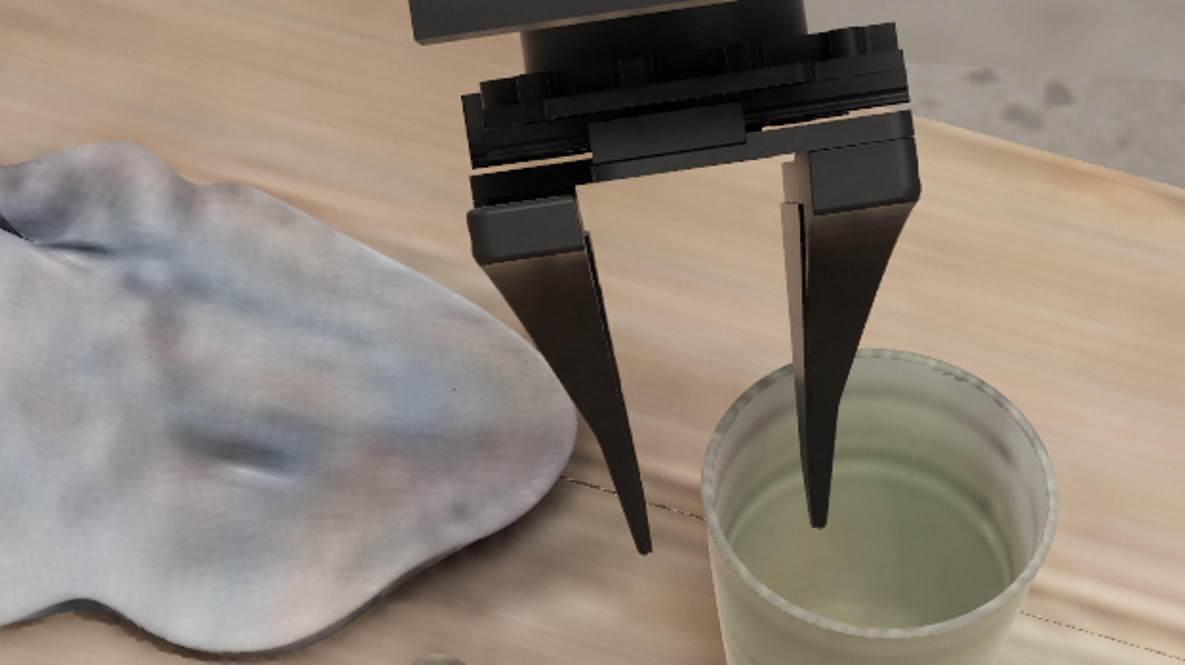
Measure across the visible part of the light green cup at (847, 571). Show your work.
Real span: about 7.3 cm
Edge pixels: (714, 591), (1051, 542)
Span in the image = sqrt((1051 - 714)^2 + (591 - 542)^2) = 341 px
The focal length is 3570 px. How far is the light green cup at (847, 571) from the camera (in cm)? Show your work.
Depth = focal length * real span / span in the image = 3570 * 7.3 / 341 = 76.4 cm
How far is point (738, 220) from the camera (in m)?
0.915
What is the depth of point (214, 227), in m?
0.886
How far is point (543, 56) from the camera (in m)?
0.697
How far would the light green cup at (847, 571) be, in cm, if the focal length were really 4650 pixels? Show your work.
Depth = focal length * real span / span in the image = 4650 * 7.3 / 341 = 99.5 cm
